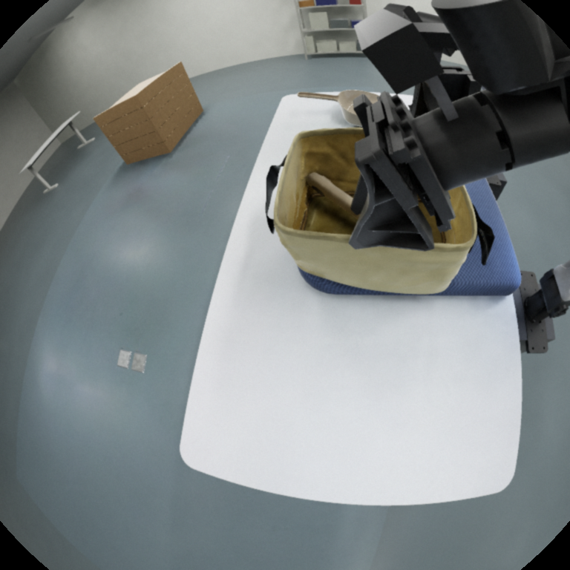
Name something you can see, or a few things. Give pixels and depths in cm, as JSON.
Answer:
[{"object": "beige brush", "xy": [330, 191], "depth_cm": 40.7}]

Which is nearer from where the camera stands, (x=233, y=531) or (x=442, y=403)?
(x=442, y=403)

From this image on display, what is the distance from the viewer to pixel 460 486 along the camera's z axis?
248 mm

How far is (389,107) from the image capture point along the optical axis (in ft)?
0.387

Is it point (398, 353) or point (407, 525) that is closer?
point (398, 353)

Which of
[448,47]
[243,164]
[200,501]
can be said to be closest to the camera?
[448,47]

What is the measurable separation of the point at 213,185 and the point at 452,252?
1.817 metres

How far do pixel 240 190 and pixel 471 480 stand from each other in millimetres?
1827

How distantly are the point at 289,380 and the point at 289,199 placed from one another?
0.283 meters

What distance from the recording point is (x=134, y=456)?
1.002 m

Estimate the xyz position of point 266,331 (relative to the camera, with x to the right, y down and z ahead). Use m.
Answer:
(-0.031, 0.080, 0.434)

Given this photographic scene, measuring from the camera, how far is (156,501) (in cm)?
87.5

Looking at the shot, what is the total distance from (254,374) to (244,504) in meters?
0.957

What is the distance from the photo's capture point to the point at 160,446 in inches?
40.04

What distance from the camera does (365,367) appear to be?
37.6 cm

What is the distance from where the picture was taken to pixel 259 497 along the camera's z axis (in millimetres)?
849

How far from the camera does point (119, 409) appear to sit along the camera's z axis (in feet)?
3.735

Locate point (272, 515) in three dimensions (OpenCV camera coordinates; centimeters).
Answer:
(-5.7, 101.8, 80.0)
